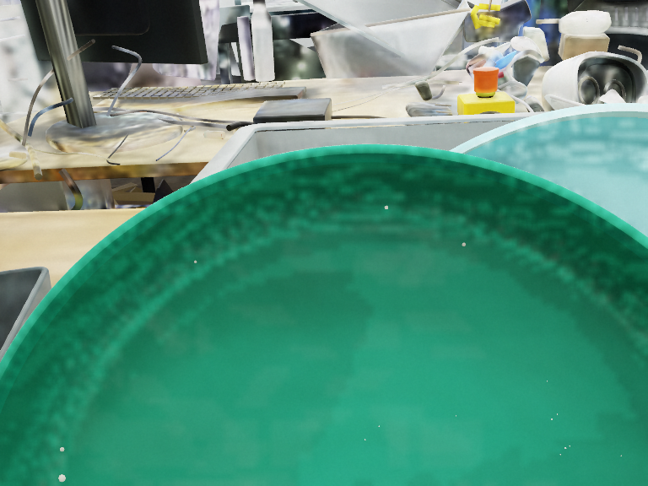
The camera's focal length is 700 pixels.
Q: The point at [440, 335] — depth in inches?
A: 6.4 inches from the camera.
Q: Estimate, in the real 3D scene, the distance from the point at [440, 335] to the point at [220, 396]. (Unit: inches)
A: My estimate is 2.1 inches.
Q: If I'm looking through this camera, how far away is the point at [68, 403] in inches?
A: Roughly 6.8 inches from the viewpoint.
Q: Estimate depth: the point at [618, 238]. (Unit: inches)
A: It's about 5.7 inches away.
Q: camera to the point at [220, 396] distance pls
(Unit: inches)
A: 6.6 inches or so.
